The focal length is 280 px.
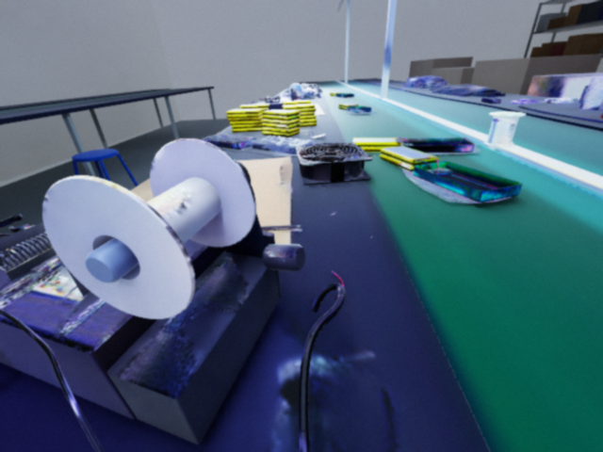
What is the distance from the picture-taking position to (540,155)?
539 mm

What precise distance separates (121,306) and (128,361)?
1.34 inches

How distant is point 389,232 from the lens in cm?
34.5

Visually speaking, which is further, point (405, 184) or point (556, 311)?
point (405, 184)

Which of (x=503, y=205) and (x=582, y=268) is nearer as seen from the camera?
(x=582, y=268)

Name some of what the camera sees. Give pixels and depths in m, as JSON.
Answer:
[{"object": "soldering machine", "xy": [114, 305], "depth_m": 0.131}, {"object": "square fan", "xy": [343, 167], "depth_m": 0.479}, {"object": "bag", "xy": [425, 184], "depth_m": 0.463}, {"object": "battery", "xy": [289, 117], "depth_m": 0.828}]

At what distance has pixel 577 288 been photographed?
246 millimetres

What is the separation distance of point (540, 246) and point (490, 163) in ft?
1.052

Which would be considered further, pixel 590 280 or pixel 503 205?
pixel 503 205

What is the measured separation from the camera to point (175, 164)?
0.516 feet

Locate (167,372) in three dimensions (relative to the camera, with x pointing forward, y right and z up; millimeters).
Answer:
(135, -66, -72)

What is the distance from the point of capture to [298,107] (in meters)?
0.973

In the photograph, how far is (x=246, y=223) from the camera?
0.165 metres

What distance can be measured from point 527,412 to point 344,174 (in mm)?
385

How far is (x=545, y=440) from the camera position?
0.149 metres

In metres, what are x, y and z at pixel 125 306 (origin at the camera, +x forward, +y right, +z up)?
(0.129, -0.081, -0.037)

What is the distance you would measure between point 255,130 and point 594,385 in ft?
3.155

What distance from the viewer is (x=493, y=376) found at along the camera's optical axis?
181mm
